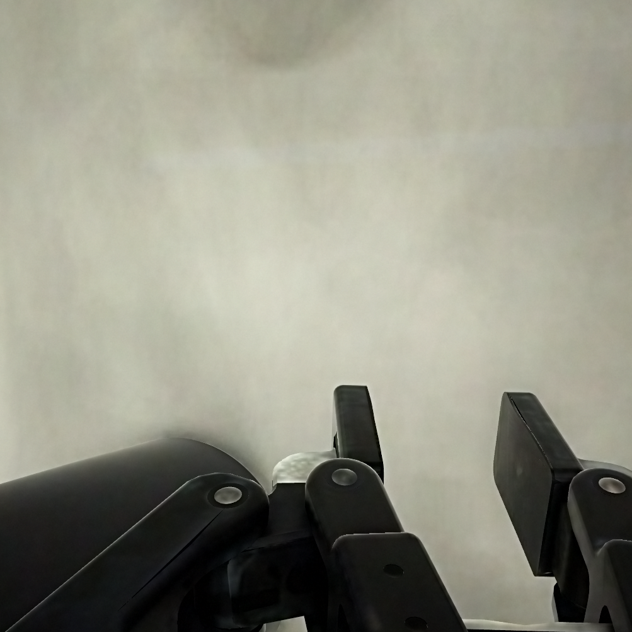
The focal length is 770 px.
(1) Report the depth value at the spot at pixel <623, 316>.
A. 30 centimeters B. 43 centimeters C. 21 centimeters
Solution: C
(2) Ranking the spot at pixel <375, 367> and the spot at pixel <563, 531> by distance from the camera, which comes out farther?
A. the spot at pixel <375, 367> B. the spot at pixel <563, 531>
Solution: A
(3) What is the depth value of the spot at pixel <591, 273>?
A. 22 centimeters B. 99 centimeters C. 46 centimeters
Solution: A
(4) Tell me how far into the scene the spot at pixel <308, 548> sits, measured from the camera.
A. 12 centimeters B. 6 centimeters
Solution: A
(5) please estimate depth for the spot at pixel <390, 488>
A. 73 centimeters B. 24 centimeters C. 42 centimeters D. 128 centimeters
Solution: B
